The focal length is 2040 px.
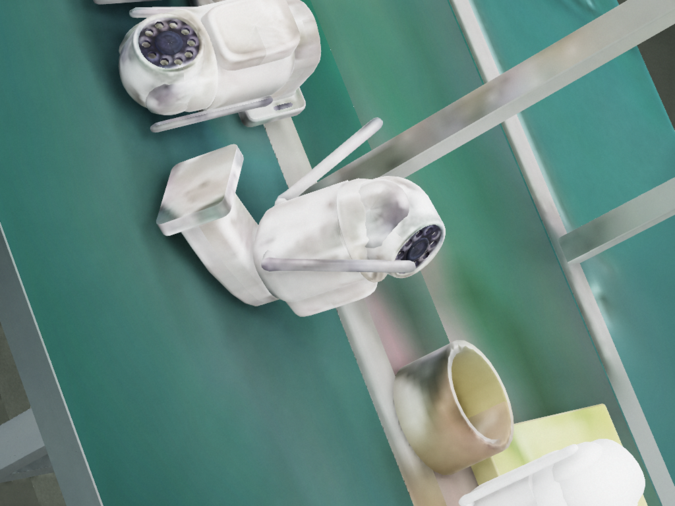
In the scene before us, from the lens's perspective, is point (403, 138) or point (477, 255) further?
point (477, 255)

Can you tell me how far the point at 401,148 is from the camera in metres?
1.689

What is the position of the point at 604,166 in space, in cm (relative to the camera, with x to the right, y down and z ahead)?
(30.0, -9.8, 229.1)

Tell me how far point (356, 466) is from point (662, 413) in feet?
1.846

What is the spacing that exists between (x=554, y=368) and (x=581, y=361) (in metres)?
0.057

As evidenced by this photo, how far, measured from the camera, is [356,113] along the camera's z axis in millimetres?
1931

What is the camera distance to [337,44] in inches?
77.08

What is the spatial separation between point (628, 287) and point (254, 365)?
0.690 metres

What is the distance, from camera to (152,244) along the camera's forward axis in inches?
63.10

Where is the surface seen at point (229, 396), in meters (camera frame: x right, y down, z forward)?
(-0.084, 0.113, 1.595)

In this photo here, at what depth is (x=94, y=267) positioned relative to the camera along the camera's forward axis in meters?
1.537

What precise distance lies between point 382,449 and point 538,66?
1.164 feet

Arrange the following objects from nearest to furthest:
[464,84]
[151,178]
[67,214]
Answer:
[67,214] → [151,178] → [464,84]

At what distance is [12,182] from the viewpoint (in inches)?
59.28

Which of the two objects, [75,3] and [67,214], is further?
[75,3]

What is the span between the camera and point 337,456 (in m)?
1.670

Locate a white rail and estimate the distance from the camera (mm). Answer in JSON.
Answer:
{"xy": [413, 470], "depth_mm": 1745}

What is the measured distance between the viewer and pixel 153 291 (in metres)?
1.578
